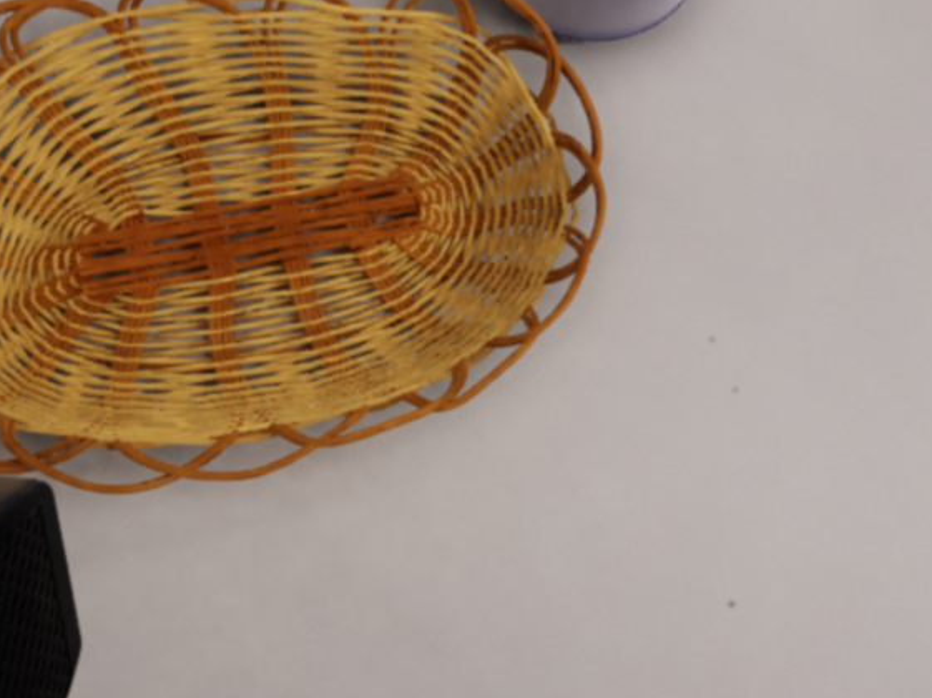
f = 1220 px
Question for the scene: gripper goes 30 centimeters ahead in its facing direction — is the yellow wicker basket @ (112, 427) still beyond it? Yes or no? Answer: No
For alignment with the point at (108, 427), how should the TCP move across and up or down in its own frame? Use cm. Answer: 10.3 centimeters to the left and 7.3 centimeters down
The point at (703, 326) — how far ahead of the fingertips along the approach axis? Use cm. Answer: 21.0 centimeters
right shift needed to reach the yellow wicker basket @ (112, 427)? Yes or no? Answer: No
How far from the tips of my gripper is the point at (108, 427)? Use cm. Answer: 19.8 centimeters
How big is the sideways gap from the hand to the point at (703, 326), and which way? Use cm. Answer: 4.5 centimeters to the right
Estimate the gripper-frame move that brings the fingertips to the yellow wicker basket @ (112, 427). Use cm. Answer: 10.3 centimeters to the left, 7.3 centimeters down and 15.3 centimeters forward
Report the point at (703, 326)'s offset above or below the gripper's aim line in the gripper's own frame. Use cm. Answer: 7.5 centimeters down
